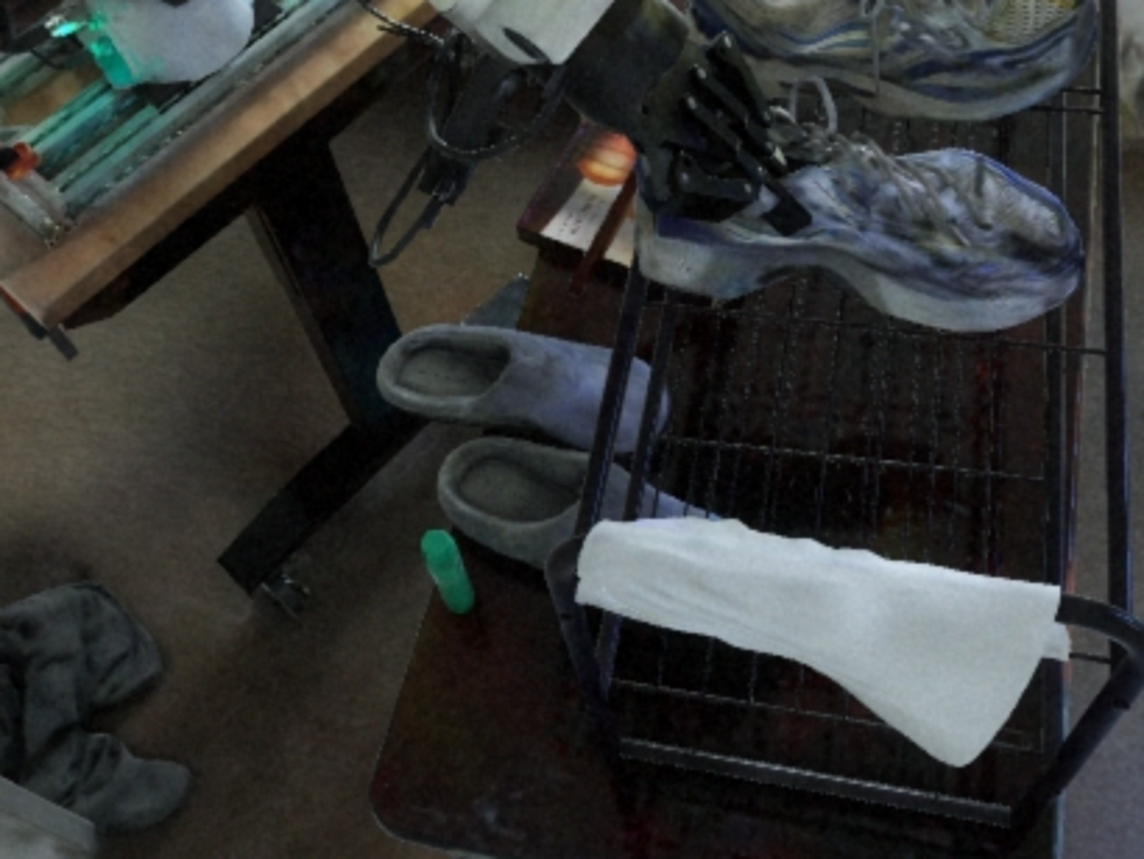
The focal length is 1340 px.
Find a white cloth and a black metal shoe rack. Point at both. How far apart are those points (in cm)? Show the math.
White cloth: at (913, 654), depth ≈ 61.3 cm
Black metal shoe rack: at (1139, 662), depth ≈ 62.1 cm
Offset in the image plane ≈ 10.7 cm
Depth offset = 62.1 − 61.3 = 0.8 cm
Total distance = √(offset in the image plane² + depth offset²) = √(10.7² + 0.8²) = 10.7 cm
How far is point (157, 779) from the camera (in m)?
1.806
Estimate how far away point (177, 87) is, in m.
1.343
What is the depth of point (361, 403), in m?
1.815
